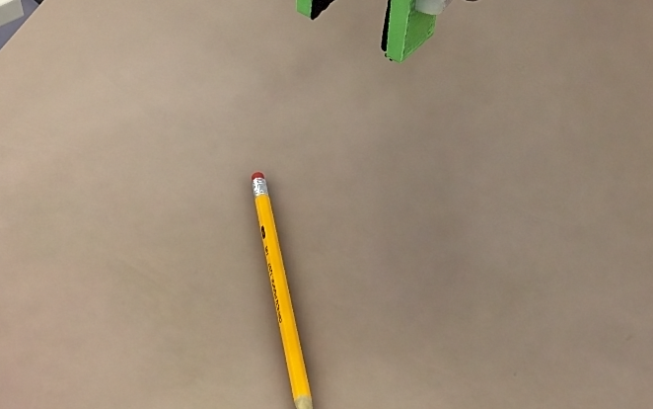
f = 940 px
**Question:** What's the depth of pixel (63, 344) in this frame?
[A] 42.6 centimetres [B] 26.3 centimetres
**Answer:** [A] 42.6 centimetres

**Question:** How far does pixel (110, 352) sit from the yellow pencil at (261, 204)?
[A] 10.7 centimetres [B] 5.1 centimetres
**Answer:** [A] 10.7 centimetres

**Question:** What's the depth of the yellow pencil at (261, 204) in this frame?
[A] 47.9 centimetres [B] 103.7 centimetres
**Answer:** [A] 47.9 centimetres

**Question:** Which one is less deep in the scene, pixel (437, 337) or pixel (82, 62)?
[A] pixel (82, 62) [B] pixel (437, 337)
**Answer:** [B] pixel (437, 337)

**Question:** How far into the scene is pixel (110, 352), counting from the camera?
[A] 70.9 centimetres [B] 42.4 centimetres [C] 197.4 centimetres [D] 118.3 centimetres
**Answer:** [B] 42.4 centimetres

